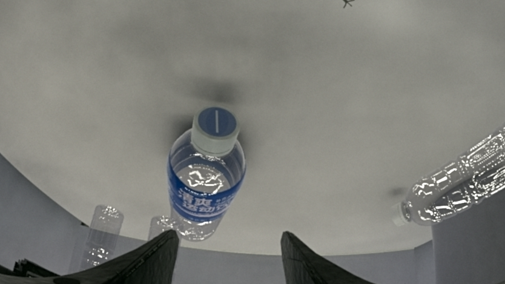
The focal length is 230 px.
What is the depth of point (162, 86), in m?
0.168
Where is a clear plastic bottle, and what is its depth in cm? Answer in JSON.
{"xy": [193, 220], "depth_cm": 21.2}
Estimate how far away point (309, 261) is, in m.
0.076
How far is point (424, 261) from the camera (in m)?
0.579
